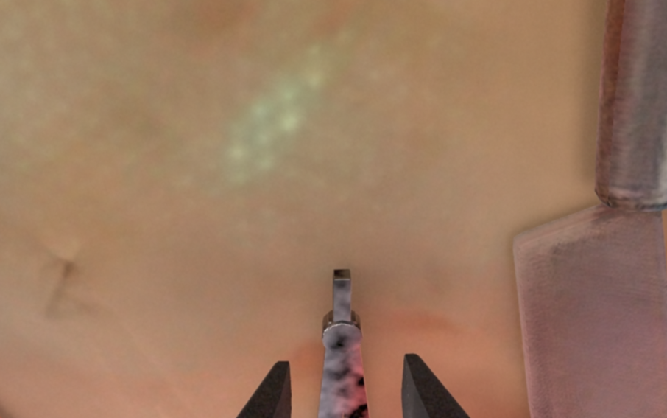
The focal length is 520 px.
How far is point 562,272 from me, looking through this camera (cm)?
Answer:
Its depth is about 13.5 centimeters.
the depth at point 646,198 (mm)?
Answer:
About 113 millimeters.
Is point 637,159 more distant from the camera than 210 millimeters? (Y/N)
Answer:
N
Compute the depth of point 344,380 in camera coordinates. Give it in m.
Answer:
About 0.155 meters.
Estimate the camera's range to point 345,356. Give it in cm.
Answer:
Estimated at 15.1 centimeters.
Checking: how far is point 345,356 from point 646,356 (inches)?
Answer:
Estimated: 3.4 inches.
